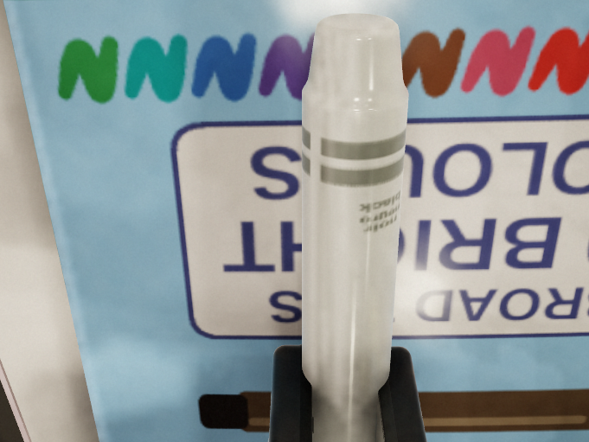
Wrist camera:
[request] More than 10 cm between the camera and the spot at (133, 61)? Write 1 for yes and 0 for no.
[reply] 1
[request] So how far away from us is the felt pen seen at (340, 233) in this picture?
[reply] 10.3 cm
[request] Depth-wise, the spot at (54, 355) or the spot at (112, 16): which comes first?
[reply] the spot at (112, 16)
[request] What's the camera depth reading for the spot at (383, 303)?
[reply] 11.1 cm
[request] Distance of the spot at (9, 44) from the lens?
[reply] 14.7 cm
